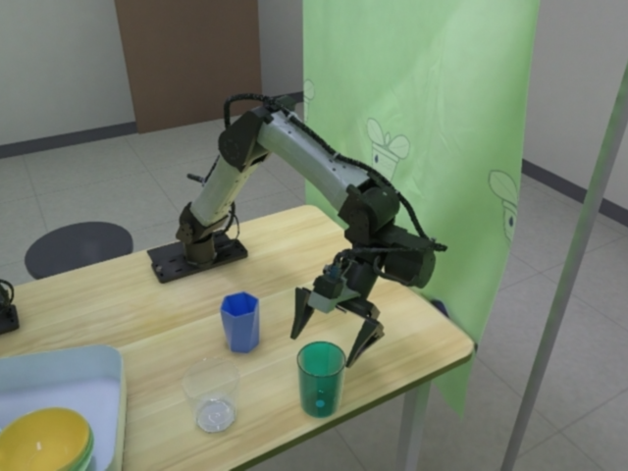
The distance from the camera to the blue hexagonal cup at (240, 319) is 932 millimeters.
The camera sees the green cup at (319, 366) at a depth of 885 millimeters.
The estimated depth of the spot at (373, 358) from the camera is 971 millimeters.
Out of the clear cup at (216, 384) and the spot at (379, 306), closest to the camera is the clear cup at (216, 384).
Measured from the camera, the closer of the spot at (235, 229) and the spot at (103, 330) is the spot at (103, 330).
Relative to the camera, the spot at (624, 460) sits at a depth of 1633 millimeters.
